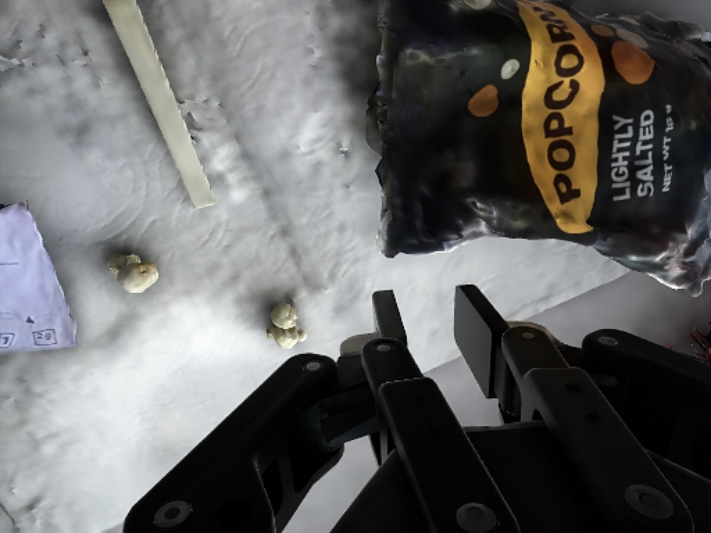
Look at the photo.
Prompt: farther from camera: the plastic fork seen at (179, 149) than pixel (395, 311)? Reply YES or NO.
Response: YES

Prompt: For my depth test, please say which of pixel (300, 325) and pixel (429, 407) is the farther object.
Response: Pixel (300, 325)

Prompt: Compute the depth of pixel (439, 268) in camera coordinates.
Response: 244 mm

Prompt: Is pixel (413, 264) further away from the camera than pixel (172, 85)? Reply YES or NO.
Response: YES

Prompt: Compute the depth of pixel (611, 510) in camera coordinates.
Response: 69 mm

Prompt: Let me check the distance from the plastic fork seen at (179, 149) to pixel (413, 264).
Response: 119 mm

